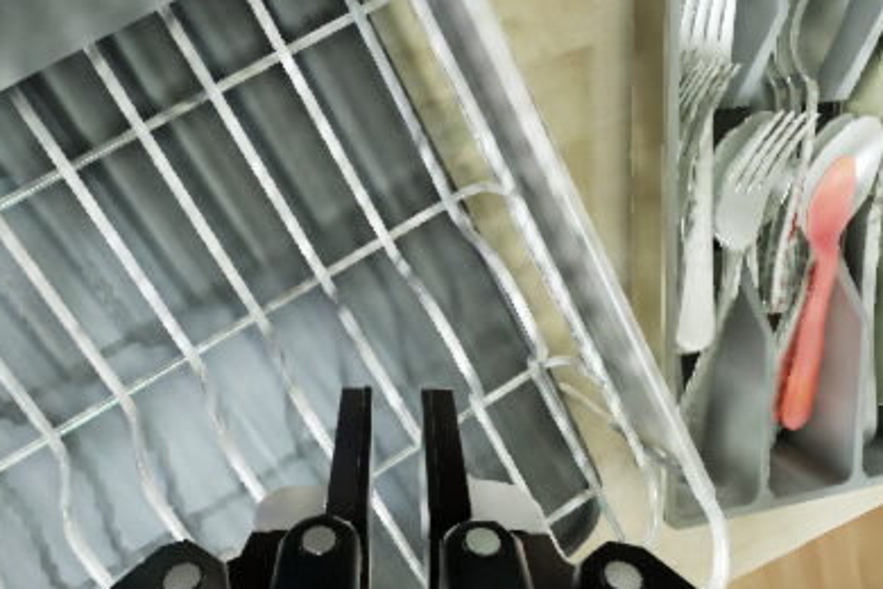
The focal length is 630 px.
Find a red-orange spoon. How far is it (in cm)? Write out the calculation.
Location: (838, 200)
Edge pixels: (786, 427), (839, 158)
Size in the image = √((839 - 786)² + (427 - 158)²) = 274 px
Actual size ≈ 15.5 cm
Depth = focal length × actual size / size in the image = 630 × 15.5 / 274 = 35.6 cm
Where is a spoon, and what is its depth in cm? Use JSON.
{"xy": [809, 48], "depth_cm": 33.0}
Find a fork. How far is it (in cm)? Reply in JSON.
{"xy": [736, 205], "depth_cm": 32.9}
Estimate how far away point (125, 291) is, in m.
0.270
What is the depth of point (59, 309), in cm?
23.7
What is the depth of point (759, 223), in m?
0.332
